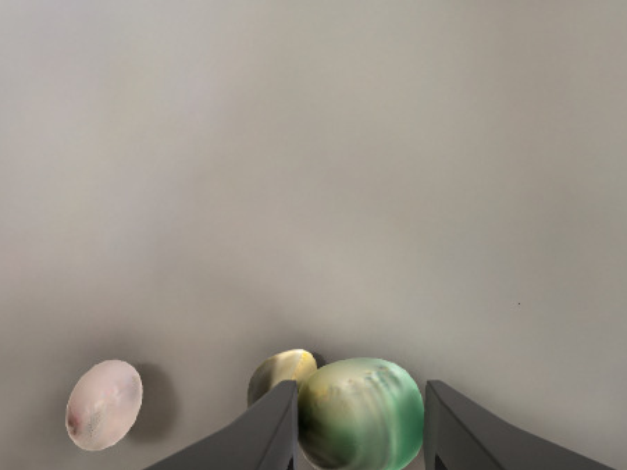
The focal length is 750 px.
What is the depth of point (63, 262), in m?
0.144
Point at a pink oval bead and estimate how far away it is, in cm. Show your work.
Location: (92, 422)
Endpoints: (77, 444), (130, 365)
Apparent size = √((130 − 77)² + (444 − 365)²) = 95 px
True size ≈ 1.7 cm
Depth = focal length × true size / apparent size = 750 × 1.7 / 95 = 13.4 cm
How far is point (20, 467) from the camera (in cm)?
16.3
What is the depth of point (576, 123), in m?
0.132
